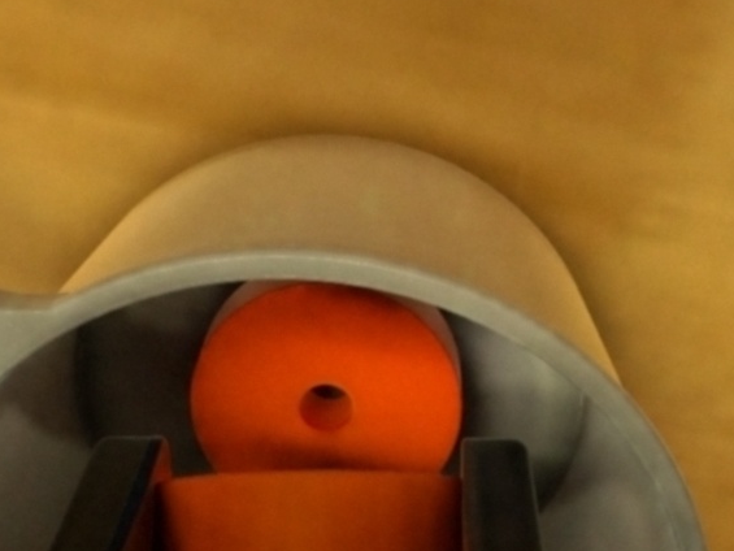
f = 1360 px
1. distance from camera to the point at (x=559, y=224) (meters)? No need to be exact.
0.19 m
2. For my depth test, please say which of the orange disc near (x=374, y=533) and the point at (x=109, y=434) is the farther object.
the point at (x=109, y=434)
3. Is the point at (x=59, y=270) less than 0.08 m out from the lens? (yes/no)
no
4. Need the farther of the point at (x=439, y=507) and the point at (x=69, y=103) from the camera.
the point at (x=69, y=103)
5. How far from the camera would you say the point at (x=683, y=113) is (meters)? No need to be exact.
0.18 m
